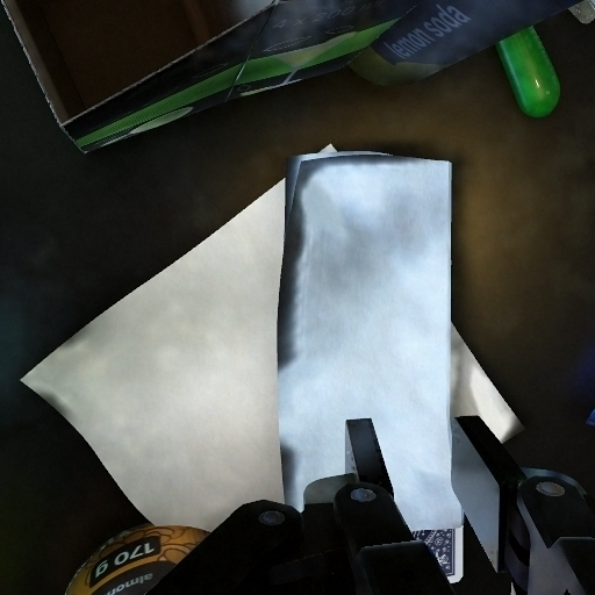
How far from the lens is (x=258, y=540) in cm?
10.8

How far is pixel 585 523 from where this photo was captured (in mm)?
109

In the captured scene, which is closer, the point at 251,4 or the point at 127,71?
the point at 251,4

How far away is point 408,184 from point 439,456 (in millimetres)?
123

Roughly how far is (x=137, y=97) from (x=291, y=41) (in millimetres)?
52

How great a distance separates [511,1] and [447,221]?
0.122 meters

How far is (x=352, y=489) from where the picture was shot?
4.80 inches

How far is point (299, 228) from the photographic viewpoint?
0.242m

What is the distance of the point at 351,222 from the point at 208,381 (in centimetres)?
9.1

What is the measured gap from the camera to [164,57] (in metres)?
0.242

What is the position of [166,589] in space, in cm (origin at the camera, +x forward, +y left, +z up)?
(9.5, 2.0, -4.6)

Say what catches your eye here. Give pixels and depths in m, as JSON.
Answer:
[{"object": "green spoon", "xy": [533, 78], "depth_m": 0.278}]

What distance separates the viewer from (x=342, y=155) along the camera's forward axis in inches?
10.15

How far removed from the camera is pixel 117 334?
24.9 centimetres

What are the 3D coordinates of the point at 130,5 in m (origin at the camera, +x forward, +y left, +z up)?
(0.237, 0.065, 0.113)

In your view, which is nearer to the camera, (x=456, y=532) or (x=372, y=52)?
(x=372, y=52)

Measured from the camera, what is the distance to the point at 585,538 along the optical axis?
0.324ft

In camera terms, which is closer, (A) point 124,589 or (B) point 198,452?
(A) point 124,589
